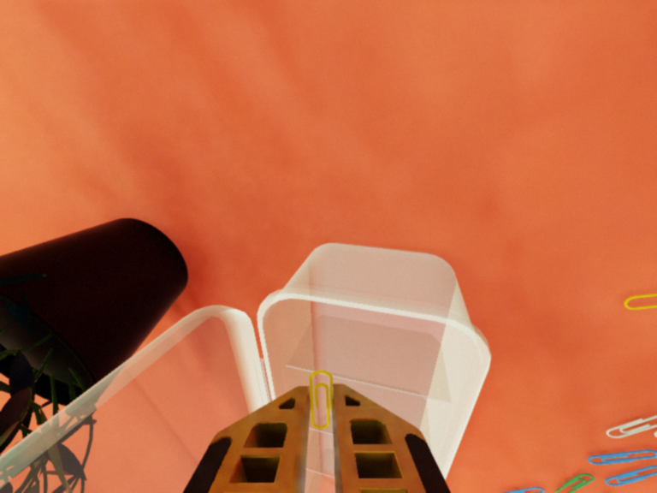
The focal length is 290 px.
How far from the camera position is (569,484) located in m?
0.203

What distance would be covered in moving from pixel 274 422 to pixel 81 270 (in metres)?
0.118

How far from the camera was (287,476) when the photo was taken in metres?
0.074

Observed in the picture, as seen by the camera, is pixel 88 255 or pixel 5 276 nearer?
pixel 5 276

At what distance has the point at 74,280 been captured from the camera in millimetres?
134

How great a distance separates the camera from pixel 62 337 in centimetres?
12.0

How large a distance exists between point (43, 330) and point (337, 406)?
0.134 m

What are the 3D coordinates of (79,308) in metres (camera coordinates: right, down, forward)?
(-0.109, 0.027, 0.130)

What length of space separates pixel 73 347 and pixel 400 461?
0.134m

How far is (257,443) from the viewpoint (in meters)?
0.095

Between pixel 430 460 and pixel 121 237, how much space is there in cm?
18.0

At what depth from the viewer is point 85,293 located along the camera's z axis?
13.4cm

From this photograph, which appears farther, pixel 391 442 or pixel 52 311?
pixel 52 311

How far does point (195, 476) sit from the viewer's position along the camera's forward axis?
0.074 metres

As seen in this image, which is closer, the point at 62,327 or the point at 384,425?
the point at 384,425

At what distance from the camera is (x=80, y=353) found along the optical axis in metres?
0.125

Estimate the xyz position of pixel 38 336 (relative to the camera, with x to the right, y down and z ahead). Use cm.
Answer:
(-13.2, 4.1, 13.4)

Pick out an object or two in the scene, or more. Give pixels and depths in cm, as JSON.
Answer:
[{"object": "blue paper clip", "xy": [636, 479], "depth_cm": 18.4}, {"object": "white paper clip", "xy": [608, 430], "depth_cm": 17.1}]
